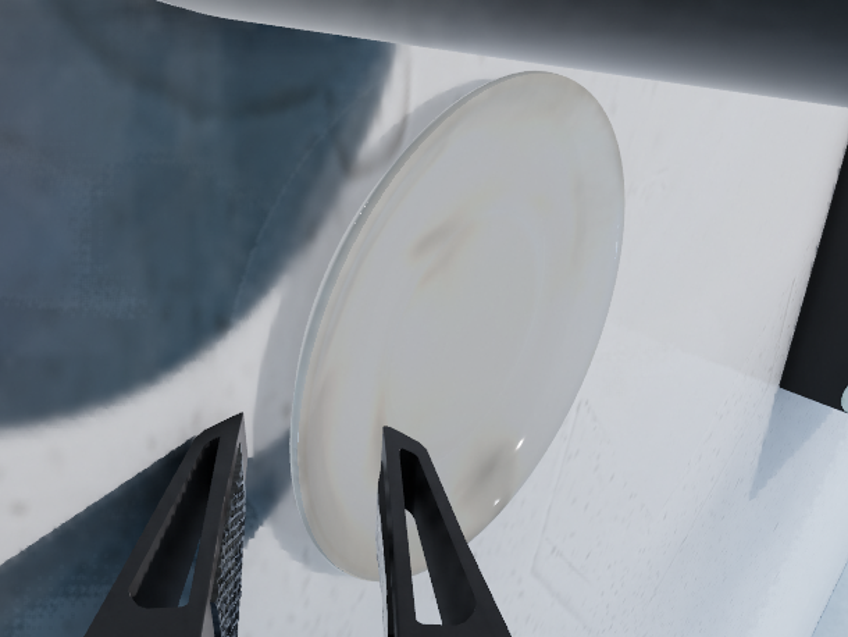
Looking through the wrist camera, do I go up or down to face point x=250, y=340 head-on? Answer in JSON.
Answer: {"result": "up"}
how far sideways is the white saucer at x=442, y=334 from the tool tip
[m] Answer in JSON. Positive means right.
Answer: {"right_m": 0.025}
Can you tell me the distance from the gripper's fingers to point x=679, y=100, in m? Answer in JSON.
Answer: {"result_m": 0.158}
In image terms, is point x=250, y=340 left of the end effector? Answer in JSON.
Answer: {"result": true}
